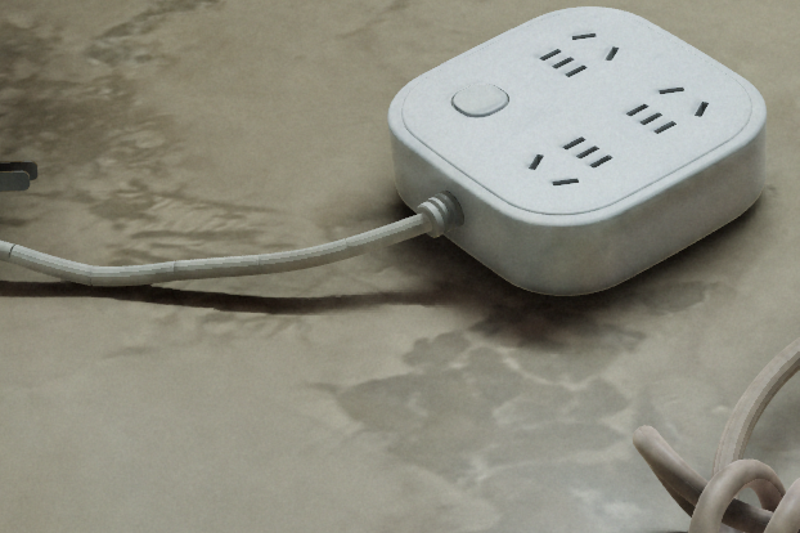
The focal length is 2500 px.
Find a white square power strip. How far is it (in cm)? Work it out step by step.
Pixel: (580, 124)
Edge pixels: (432, 224), (731, 69)
Span in the image = √((731 − 432)² + (224 − 69)²) = 337 px
Real span ≈ 10.8 cm
Depth = focal length × real span ÷ span in the image = 2500 × 10.8 ÷ 337 = 80.1 cm
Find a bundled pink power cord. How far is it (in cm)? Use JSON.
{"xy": [765, 532], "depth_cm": 59.2}
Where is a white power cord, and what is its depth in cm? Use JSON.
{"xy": [243, 264], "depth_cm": 75.2}
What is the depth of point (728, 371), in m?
0.71
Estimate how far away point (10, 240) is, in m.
0.79
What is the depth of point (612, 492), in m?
0.67
